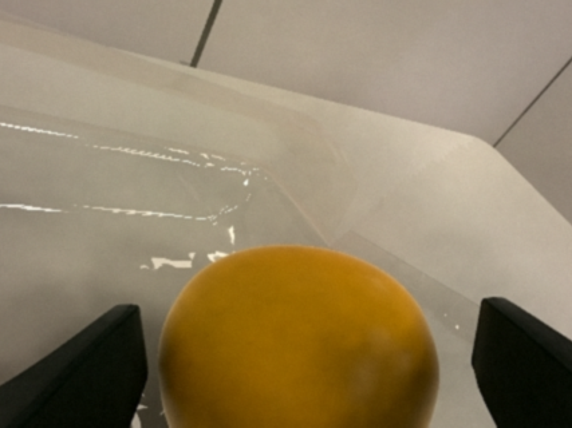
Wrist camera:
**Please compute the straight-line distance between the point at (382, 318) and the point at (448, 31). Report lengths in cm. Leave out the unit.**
36.5

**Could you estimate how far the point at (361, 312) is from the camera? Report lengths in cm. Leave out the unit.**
10.4

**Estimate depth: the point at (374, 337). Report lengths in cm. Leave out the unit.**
10.2

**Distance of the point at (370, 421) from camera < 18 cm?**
yes

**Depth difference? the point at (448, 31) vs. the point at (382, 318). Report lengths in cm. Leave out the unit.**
29.5

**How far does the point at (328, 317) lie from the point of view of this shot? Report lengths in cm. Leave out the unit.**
10.1

